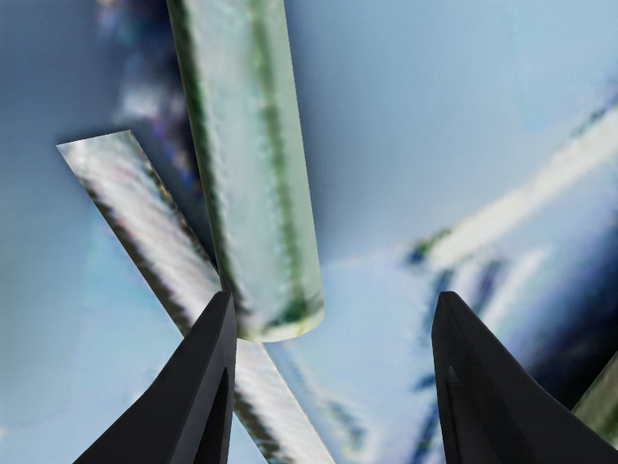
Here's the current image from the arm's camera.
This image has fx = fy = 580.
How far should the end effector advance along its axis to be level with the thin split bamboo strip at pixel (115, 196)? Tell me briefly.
Approximately 6.3 cm.
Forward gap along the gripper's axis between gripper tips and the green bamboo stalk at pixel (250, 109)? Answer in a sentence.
The green bamboo stalk at pixel (250, 109) is 5.1 cm ahead.
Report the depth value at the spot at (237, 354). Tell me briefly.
About 19.9 cm.
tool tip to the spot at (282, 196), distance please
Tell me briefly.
Around 4.5 cm, I'd say.
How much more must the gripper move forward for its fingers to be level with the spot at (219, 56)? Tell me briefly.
The spot at (219, 56): 5.6 cm.
